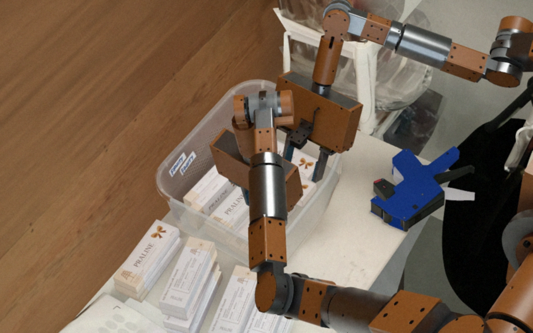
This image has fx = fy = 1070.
Edge to edge, the white box at (182,277) spans 0.06 m.
